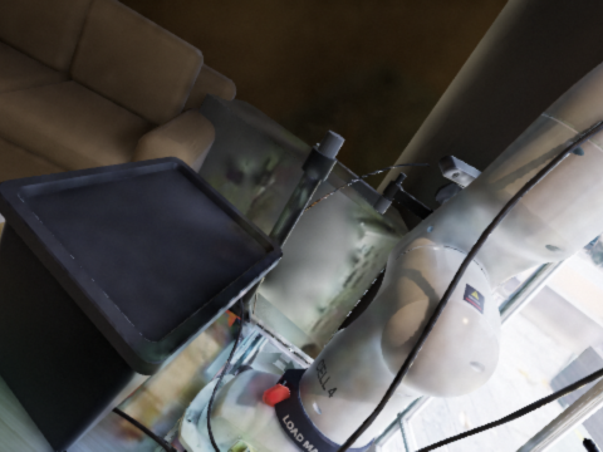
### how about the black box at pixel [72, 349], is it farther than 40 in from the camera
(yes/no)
no

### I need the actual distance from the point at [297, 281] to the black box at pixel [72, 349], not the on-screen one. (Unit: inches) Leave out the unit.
66.9

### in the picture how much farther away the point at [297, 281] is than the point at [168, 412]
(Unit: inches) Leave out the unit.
60.2

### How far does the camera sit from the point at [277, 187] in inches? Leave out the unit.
82.0

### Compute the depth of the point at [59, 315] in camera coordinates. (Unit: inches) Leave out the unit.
17.7

